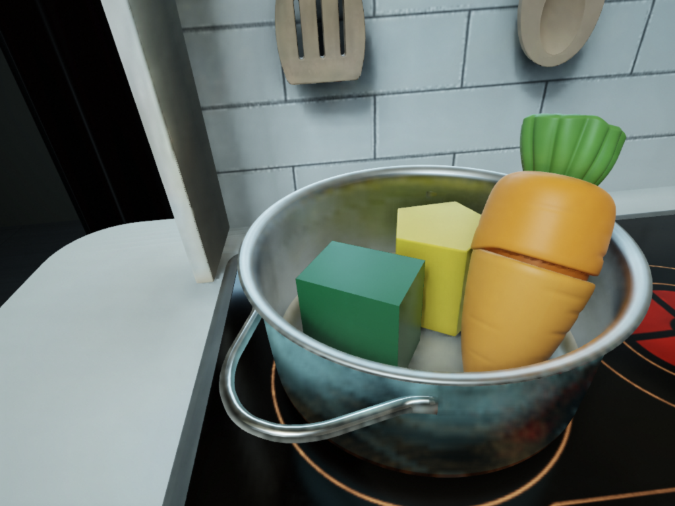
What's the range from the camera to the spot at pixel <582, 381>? Around 10.0 centimeters
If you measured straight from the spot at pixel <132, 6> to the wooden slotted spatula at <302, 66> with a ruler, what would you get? Around 7.5 centimeters
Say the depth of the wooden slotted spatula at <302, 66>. Around 19.1 centimeters
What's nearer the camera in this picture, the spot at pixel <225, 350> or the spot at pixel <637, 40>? The spot at pixel <225, 350>
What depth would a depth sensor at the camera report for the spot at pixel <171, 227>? Around 26.5 centimeters
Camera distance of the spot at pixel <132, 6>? Around 14.2 centimeters
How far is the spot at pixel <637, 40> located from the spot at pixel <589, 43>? Around 2.7 centimeters
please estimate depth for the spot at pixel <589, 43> Around 21.9 centimeters
